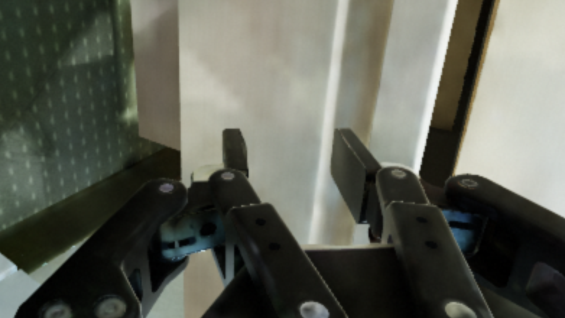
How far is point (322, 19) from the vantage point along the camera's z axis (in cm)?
18.6

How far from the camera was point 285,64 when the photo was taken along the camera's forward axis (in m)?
0.20

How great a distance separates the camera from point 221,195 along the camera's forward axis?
11.5 centimetres

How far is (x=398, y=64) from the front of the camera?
0.18 metres

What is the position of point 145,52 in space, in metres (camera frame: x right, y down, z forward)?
(-0.205, -0.158, 0.568)

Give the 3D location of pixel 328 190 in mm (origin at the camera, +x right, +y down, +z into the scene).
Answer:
(22, 15, 231)

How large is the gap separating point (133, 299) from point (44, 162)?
598 mm

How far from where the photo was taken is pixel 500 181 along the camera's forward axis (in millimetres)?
420

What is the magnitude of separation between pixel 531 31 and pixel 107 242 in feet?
1.25

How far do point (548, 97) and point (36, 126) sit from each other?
1.962 ft

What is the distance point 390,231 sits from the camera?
10.9 centimetres

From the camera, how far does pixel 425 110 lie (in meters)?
0.18

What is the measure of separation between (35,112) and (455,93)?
599 millimetres

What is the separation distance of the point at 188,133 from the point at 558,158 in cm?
31.9

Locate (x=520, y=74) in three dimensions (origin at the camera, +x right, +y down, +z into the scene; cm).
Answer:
(19.4, -7.4, 37.8)

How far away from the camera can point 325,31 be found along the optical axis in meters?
0.19

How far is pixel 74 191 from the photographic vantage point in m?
0.64
